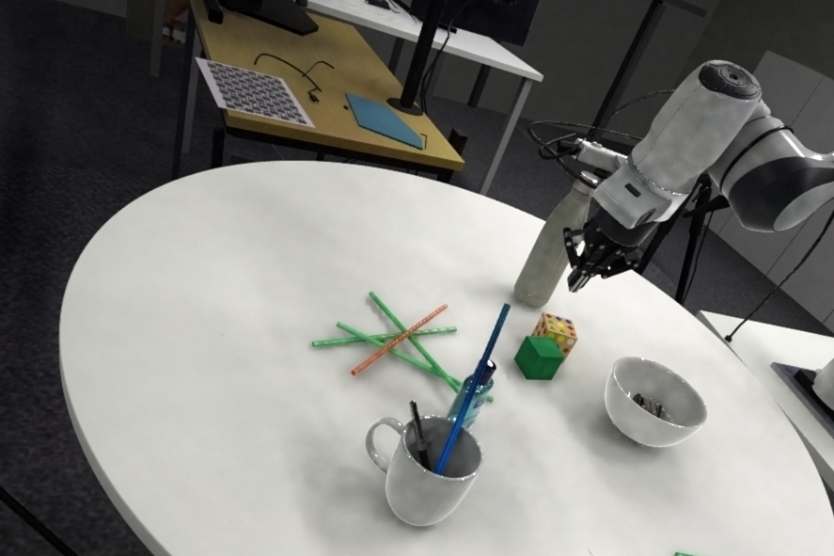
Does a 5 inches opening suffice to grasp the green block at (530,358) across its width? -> yes
